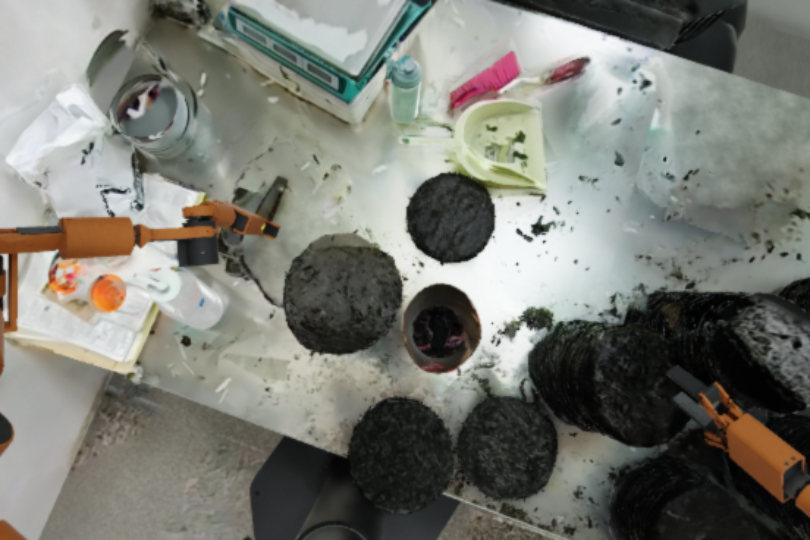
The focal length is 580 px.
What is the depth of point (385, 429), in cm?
114.2
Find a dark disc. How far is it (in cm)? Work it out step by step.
Position in the image: (395, 445)
Edges: (381, 510), (420, 405)
Size in pixels = √((420 - 381)² + (510 - 405)²) = 112 px
Actual size ≈ 21.0 cm
Distance = focal length · actual size / size in pixels = 580 · 21.0 / 112 = 108.8 cm
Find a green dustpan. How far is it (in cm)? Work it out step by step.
Position in the image: (515, 153)
Edges: (472, 177), (476, 103)
Size in pixels = √((476 - 472)² + (177 - 103)²) = 74 px
Actual size ≈ 17.8 cm
Distance = focal length · actual size / size in pixels = 580 · 17.8 / 74 = 139.5 cm
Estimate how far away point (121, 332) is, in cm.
130.0
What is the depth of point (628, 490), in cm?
119.3
